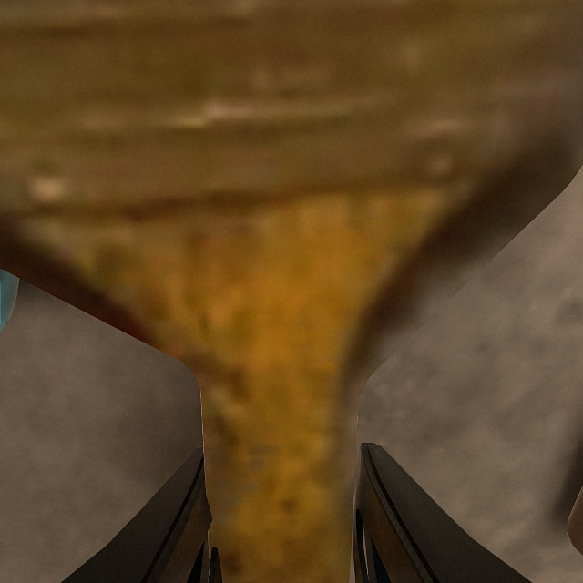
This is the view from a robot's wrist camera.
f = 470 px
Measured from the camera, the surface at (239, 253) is 6.3 centimeters away.
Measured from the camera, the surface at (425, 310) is 6.8 centimeters away.
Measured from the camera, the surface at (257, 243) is 6.2 centimeters away.
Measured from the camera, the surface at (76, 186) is 5.7 centimeters away.
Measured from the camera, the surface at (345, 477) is 8.0 centimeters away.
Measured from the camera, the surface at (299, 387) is 7.2 centimeters away.
